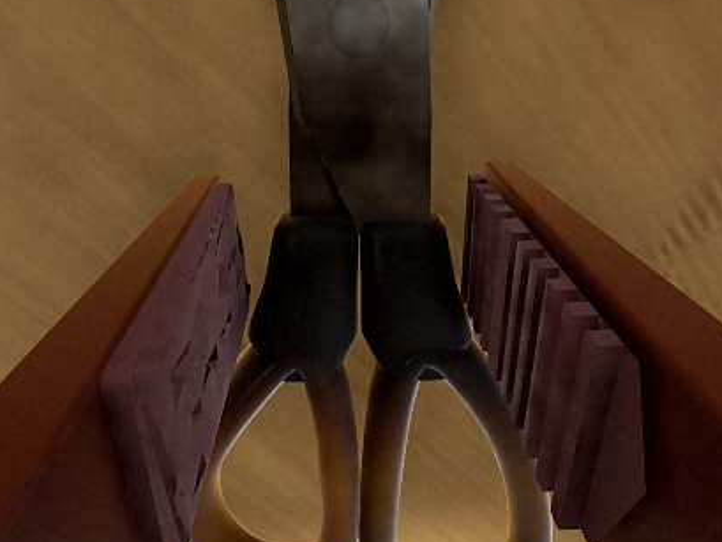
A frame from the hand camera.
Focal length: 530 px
Prompt: In this photo, does point (297, 108) lie less than 100 millimeters from the point the shot was taken from? Write 1 for yes and 0 for no.
Response: 1

Prompt: What's the z-distance of point (440, 331) from the camera? In mm, please.
Response: ~75 millimeters

Prompt: In this picture, how far from the camera is point (348, 336)? In mm, please.
Response: ~76 millimeters

Prompt: Seen from the camera, which is farther off, point (308, 108) or point (350, 408)?
Response: Point (350, 408)

